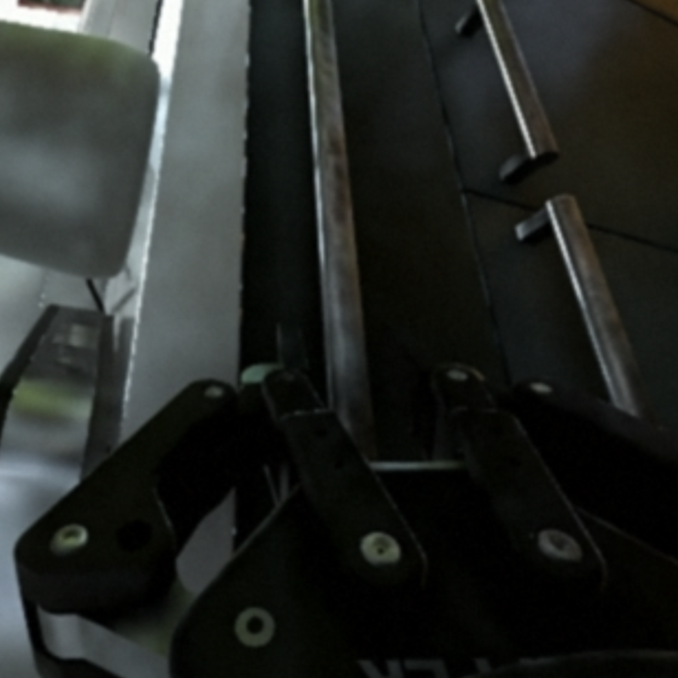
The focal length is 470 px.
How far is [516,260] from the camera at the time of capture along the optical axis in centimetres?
30.6

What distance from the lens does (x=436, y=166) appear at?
0.994 ft

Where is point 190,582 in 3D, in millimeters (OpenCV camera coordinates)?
(-45, 69, 140)

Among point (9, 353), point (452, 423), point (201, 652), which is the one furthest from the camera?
point (9, 353)

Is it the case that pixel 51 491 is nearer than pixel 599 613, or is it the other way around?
pixel 599 613

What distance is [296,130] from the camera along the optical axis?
252mm

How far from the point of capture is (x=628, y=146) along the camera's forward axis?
444 millimetres

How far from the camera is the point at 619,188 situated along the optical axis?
406 mm

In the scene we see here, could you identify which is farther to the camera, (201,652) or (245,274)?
(245,274)

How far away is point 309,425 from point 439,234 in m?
0.209

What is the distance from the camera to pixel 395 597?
0.224 feet

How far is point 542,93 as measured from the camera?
0.410 meters

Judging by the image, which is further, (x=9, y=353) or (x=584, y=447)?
(x=9, y=353)

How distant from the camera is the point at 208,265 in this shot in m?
0.175

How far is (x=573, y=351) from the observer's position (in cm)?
30.0

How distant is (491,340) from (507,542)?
0.658 ft

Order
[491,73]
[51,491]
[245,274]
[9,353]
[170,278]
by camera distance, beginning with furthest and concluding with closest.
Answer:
[9,353]
[491,73]
[245,274]
[170,278]
[51,491]

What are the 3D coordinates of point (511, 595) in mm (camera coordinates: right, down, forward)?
(23, 35, 77)

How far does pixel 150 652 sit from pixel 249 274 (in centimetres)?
15.8

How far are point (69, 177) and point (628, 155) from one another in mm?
450

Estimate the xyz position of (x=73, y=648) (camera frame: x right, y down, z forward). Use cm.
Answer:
(-4.2, 4.7, 7.3)

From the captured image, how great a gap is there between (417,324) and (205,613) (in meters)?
0.194

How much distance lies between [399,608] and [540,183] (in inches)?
13.64
